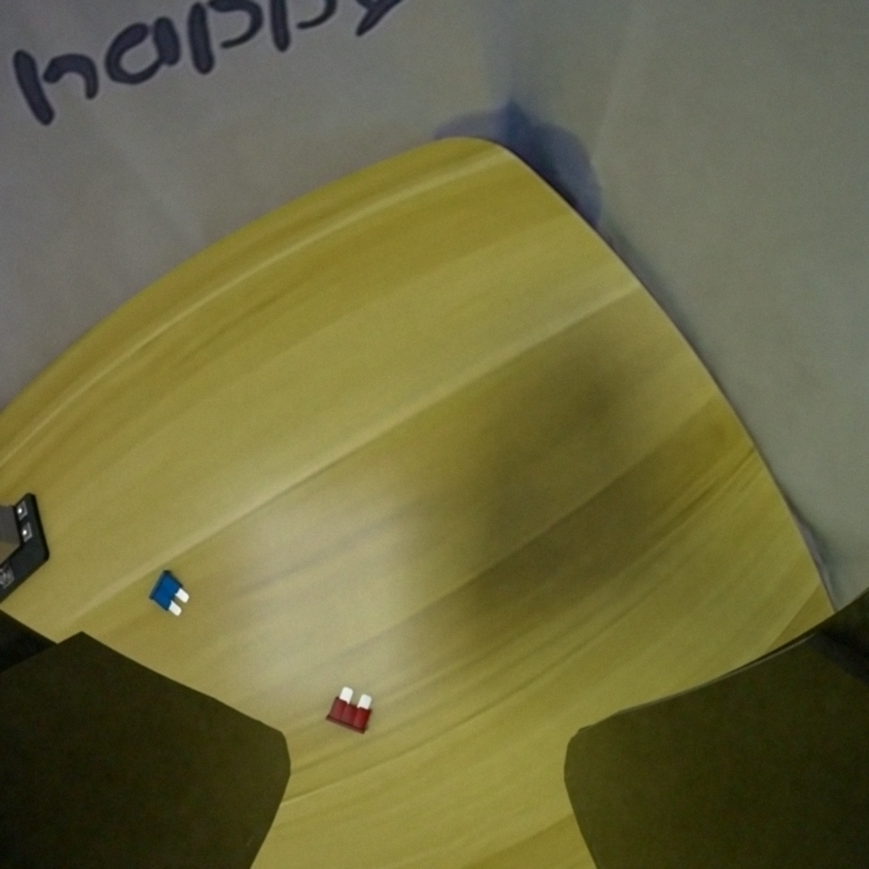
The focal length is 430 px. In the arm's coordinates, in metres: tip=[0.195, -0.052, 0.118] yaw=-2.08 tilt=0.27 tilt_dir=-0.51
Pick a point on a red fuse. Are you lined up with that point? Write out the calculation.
Red fuse: at (349, 713)
Going straight down, the gripper lands at: (429, 625)
Offset right in the picture ≈ -0.038 m
Offset up in the picture ≈ -0.045 m
Picture right, in the arm's axes = (cos(yaw), sin(yaw)) = (cos(-2.08), sin(-2.08)) = (-0.487, -0.873)
Picture up, in the arm's axes = (-sin(yaw), cos(yaw)) = (0.873, -0.487)
Move = offset right × picture right + offset up × picture up = -0.038 × (-0.487, -0.873) + (-0.045) × (0.873, -0.487) = (-0.021, 0.055) m
Goal = tip + move = (0.195, -0.052) + (-0.021, 0.055) = (0.174, 0.003) m
Distance to move = √((-0.021)² + 0.055²) = 0.059 m
Lined up (within 0.02 m)? 0.059 ≥ 0.02, so no
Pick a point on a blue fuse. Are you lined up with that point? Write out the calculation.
Blue fuse: at (163, 590)
Going straight down, the gripper lands at: (429, 625)
Offset right in the picture ≈ -0.139 m
Offset up in the picture ≈ 0.006 m
Picture right, in the arm's axes = (cos(yaw), sin(yaw)) = (cos(-2.08), sin(-2.08)) = (-0.487, -0.873)
Picture up, in the arm's axes = (-sin(yaw), cos(yaw)) = (0.873, -0.487)
Move = offset right × picture right + offset up × picture up = -0.139 × (-0.487, -0.873) + 0.006 × (0.873, -0.487) = (0.073, 0.118) m
Goal = tip + move = (0.195, -0.052) + (0.073, 0.118) = (0.268, 0.066) m
Distance to move = √(0.073² + 0.118²) = 0.139 m
Lined up (within 0.02 m)? 0.139 ≥ 0.02, so no
